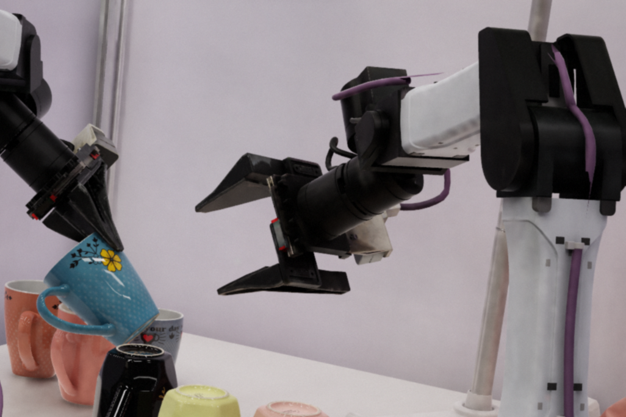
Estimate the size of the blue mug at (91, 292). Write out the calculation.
Real size ≈ 11.7 cm
Edges: (59, 260), (135, 337)
Size in pixels = √((135 - 59)² + (337 - 260)²) = 108 px
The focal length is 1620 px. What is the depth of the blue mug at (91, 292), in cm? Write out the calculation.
Distance from the camera = focal length × real size / size in pixels = 1620 × 11.7 / 108 = 175.5 cm
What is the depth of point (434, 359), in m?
2.05
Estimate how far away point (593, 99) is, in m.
1.16
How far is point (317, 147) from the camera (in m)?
2.09
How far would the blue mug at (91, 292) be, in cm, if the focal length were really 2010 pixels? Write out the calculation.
Distance from the camera = focal length × real size / size in pixels = 2010 × 11.7 / 108 = 217.8 cm
